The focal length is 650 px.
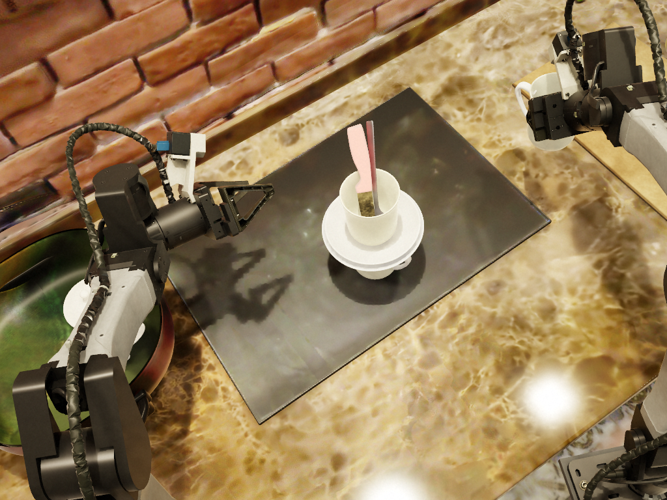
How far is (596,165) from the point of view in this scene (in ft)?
3.872

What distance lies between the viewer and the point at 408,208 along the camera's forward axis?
1.021 meters

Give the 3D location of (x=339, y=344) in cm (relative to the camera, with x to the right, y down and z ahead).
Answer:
(0.9, 15.2, 104.8)

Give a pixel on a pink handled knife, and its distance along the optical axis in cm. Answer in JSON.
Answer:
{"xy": [367, 209], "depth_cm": 97.5}

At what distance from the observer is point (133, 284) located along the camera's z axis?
71.7 centimetres

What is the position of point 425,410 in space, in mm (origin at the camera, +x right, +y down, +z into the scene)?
(139, 244, 988)

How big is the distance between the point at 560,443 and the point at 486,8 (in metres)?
0.928

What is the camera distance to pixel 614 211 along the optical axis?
1128mm

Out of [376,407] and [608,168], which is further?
[608,168]

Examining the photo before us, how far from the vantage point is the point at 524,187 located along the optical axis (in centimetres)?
117.1

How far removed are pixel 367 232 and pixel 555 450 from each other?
41.6cm

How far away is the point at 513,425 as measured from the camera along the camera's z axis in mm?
964

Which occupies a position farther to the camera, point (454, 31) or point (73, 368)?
point (454, 31)

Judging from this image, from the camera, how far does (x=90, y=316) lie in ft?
2.090

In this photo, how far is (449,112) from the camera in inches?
50.21

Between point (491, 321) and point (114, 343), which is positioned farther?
point (491, 321)

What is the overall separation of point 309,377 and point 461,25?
83.5 centimetres

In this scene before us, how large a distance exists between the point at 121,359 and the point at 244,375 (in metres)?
0.411
